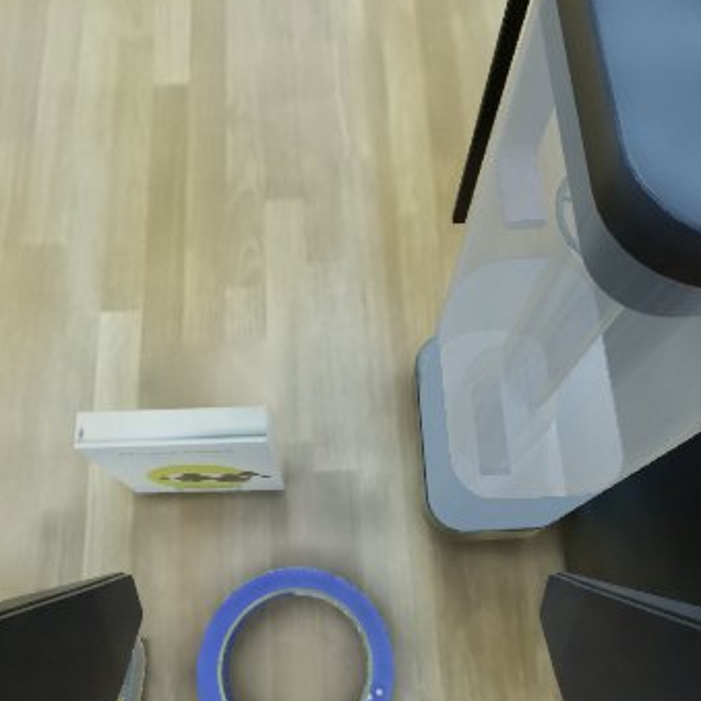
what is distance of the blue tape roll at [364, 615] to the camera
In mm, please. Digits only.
347
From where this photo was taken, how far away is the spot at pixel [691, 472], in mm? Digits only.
247
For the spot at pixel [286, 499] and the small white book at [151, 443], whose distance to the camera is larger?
spot at pixel [286, 499]
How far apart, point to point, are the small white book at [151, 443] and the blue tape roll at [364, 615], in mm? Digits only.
144
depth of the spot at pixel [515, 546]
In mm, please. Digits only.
388
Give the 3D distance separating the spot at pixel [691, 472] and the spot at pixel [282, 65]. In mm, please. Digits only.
424
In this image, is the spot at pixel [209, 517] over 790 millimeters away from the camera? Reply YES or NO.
NO
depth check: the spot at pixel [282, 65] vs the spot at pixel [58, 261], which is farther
spot at pixel [282, 65]
